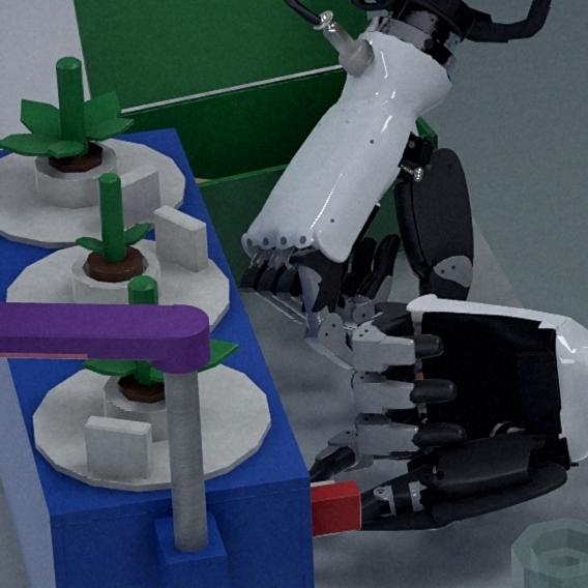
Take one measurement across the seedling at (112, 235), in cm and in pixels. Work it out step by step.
True size ≈ 5.0 cm
Edge pixels: (106, 282), (120, 178)
Size in pixels = √((120 - 106)² + (282 - 178)²) = 105 px
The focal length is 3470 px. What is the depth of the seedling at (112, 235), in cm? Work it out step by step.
Depth = focal length · true size / size in pixels = 3470 · 5.0 / 105 = 165.2 cm
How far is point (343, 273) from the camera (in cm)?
182.4
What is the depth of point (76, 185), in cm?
169.2
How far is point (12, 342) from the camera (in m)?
1.417
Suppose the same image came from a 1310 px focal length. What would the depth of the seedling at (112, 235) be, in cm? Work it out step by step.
Depth = focal length · true size / size in pixels = 1310 · 5.0 / 105 = 62.4 cm
